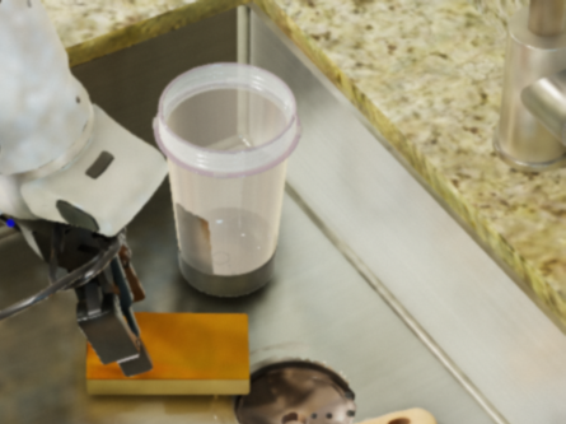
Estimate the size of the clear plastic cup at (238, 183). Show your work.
True size ≈ 17.1 cm
Edges: (215, 63), (258, 287)
Apparent size = sqrt((258 - 215)^2 + (287 - 63)^2) = 228 px
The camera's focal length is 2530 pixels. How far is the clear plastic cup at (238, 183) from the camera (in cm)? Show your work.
Distance from the camera = focal length * true size / apparent size = 2530 * 17.1 / 228 = 189.8 cm
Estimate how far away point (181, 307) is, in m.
1.88
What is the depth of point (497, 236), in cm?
170.0
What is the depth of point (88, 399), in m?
1.81
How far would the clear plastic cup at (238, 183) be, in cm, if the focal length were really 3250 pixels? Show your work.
Distance from the camera = focal length * true size / apparent size = 3250 * 17.1 / 228 = 243.8 cm
